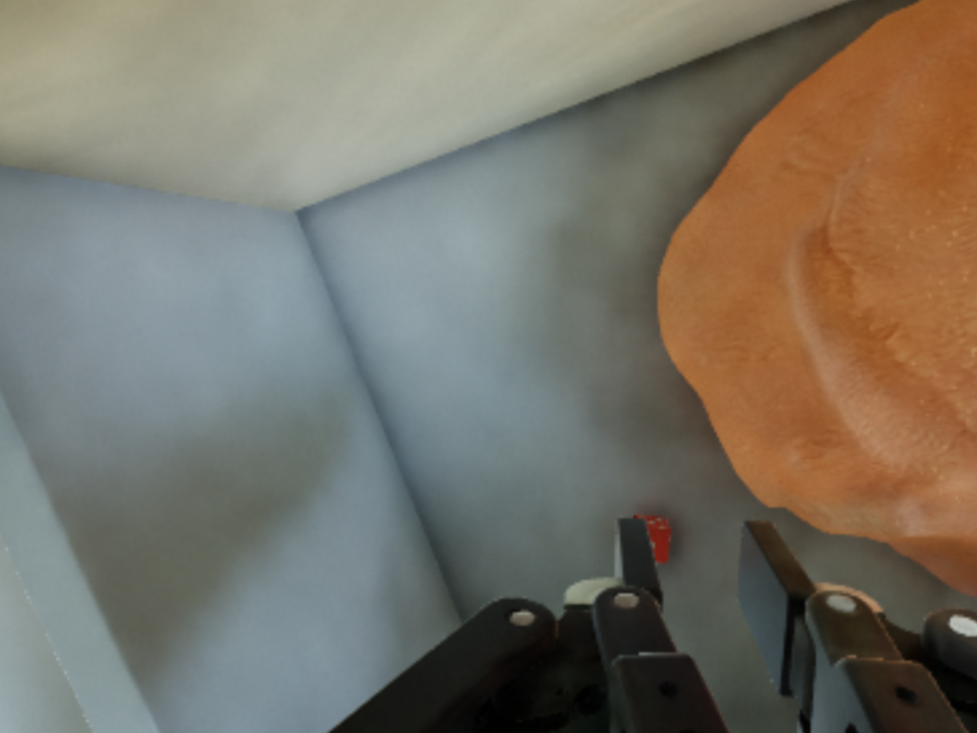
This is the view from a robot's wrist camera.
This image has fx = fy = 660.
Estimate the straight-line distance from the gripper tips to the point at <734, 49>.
About 19.6 centimetres.
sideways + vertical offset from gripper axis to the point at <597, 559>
Left 2.1 centimetres, down 5.5 centimetres.
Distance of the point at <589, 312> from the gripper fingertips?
About 12.8 centimetres.
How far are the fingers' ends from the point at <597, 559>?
About 12.8 centimetres.
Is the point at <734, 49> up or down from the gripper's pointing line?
Up.
